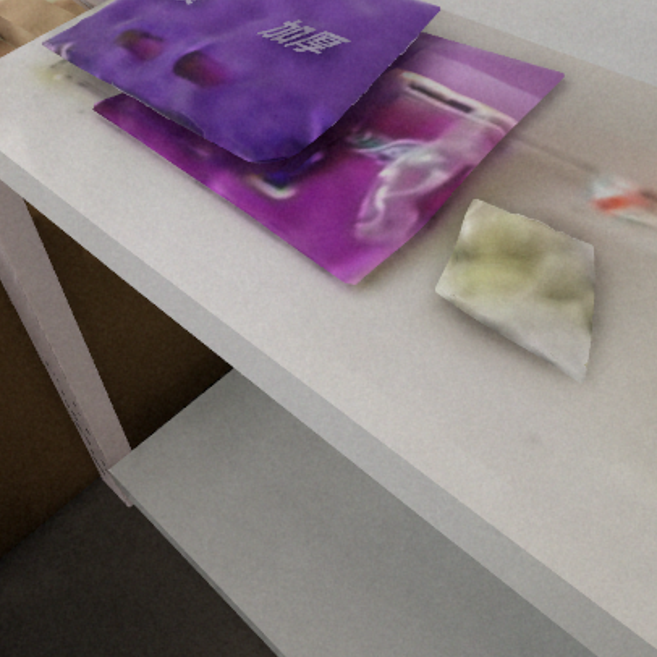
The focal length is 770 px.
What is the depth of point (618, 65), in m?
0.388
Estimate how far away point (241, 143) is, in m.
0.350
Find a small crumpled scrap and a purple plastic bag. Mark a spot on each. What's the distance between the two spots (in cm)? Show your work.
Small crumpled scrap: at (512, 264), depth ≈ 30.2 cm
Purple plastic bag: at (196, 55), depth ≈ 38.0 cm
Offset across the image ≈ 16.7 cm
Depth offset = 38.0 - 30.2 = 7.8 cm
Total distance = sqrt(offset across the image^2 + depth offset^2) = sqrt(16.7^2 + 7.8^2) = 18.4 cm
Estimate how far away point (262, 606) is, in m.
0.679
